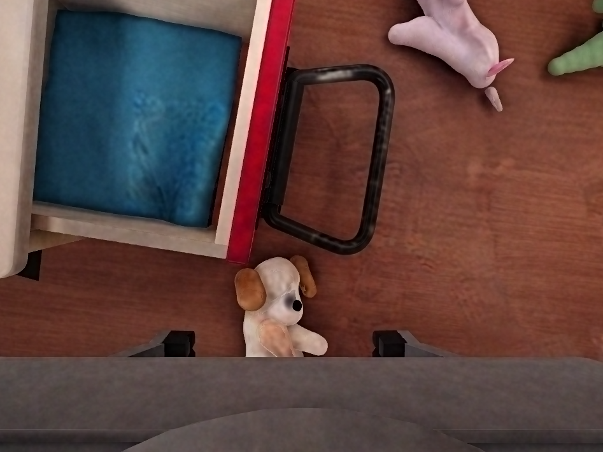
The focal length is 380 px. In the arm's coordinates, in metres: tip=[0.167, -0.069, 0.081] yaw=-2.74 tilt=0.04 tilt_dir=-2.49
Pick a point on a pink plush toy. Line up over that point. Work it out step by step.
Pink plush toy: at (472, 47)
Spot straight below the gripper: (279, 317)
Gap right in the picture ≈ 0.112 m
Gap up in the picture ≈ 0.150 m
Picture right, in the arm's axes = (cos(yaw), sin(yaw)) = (cos(-2.74), sin(-2.74)) = (-0.920, -0.391)
Picture up, in the arm's axes = (-sin(yaw), cos(yaw)) = (0.391, -0.920)
Move = gap right · picture right + gap up · picture up = 0.112 · (-0.920, -0.391) + 0.150 · (0.391, -0.920) = (-0.044, -0.182) m
Target = tip + move = (0.167, -0.069) + (-0.044, -0.182) = (0.123, -0.251) m
Length of the move = √((-0.044)² + (-0.182)²) = 0.187 m
Lined up to begin with (within 0.02 m)? 0.187 ≥ 0.02, so no
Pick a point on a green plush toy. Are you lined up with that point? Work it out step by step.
Green plush toy: at (579, 57)
Spot straight below the gripper: (279, 317)
Gap right in the picture ≈ 0.178 m
Gap up in the picture ≈ 0.147 m
Picture right, in the arm's axes = (cos(yaw), sin(yaw)) = (cos(-2.74), sin(-2.74)) = (-0.920, -0.391)
Picture up, in the arm's axes = (-sin(yaw), cos(yaw)) = (0.391, -0.920)
Move = gap right · picture right + gap up · picture up = 0.178 · (-0.920, -0.391) + 0.147 · (0.391, -0.920) = (-0.106, -0.205) m
Target = tip + move = (0.167, -0.069) + (-0.106, -0.205) = (0.061, -0.274) m
Length of the move = √((-0.106)² + (-0.205)²) = 0.231 m
Lined up (within 0.02 m)? 0.231 ≥ 0.02, so no
